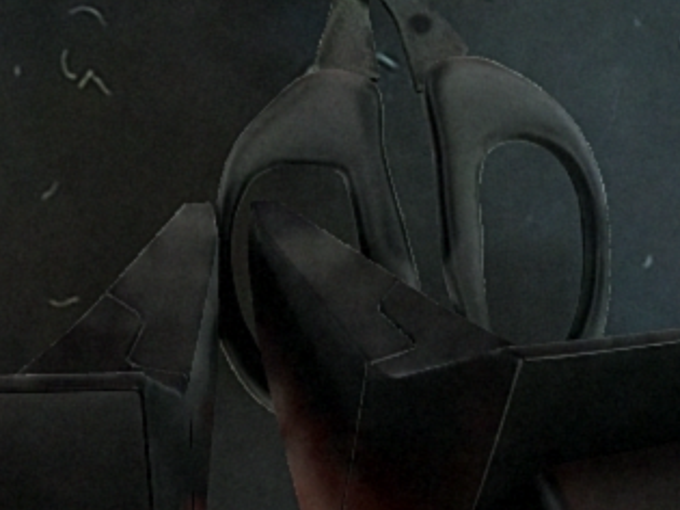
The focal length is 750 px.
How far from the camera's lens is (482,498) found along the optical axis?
0.151ft

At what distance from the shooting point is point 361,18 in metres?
0.112

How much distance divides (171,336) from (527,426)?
3.5 centimetres

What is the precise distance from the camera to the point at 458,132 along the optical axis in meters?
0.110

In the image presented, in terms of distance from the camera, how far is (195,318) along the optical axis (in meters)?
0.070

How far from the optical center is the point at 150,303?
0.239ft

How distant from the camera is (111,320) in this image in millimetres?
69

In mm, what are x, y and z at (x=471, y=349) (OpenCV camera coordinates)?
(12, 8, 67)

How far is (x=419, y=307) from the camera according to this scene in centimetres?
7.5

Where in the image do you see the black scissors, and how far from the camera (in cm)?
[320, 100], 10.8 cm

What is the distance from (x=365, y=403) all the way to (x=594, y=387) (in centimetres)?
2.6

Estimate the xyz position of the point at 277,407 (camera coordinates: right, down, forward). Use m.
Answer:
(-0.008, 0.020, 0.097)

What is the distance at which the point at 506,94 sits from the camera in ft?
0.365
